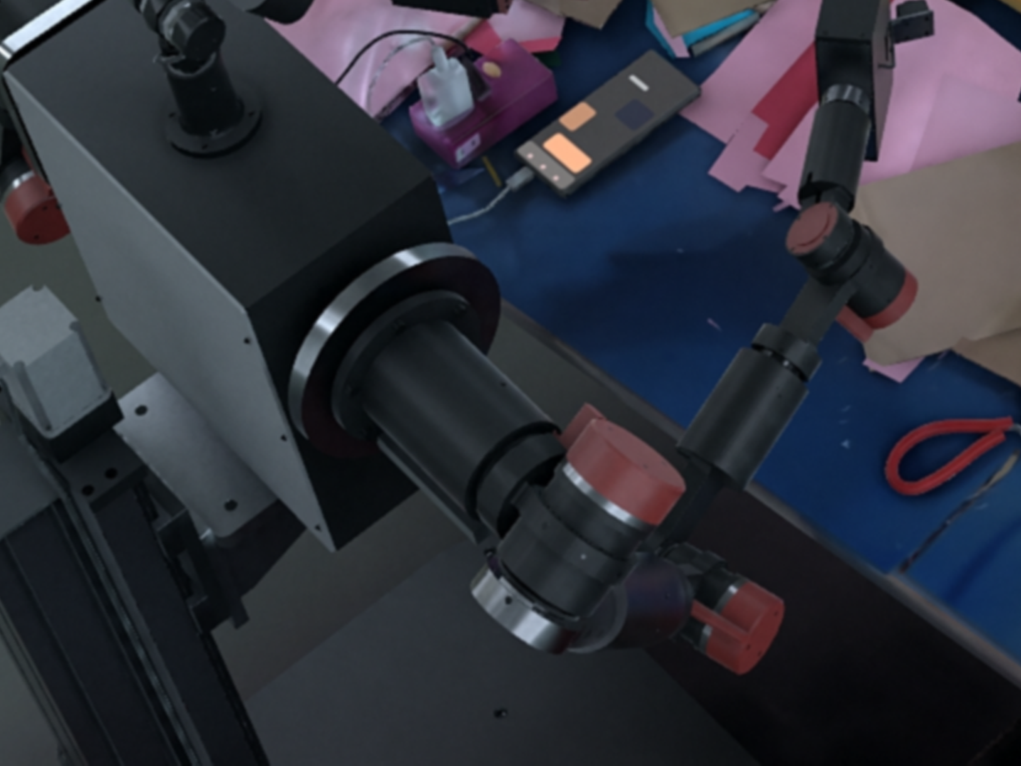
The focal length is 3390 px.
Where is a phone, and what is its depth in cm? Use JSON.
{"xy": [551, 148], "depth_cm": 292.6}
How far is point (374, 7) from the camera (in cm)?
304.7
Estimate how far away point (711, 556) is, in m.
2.453
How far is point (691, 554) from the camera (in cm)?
245.3
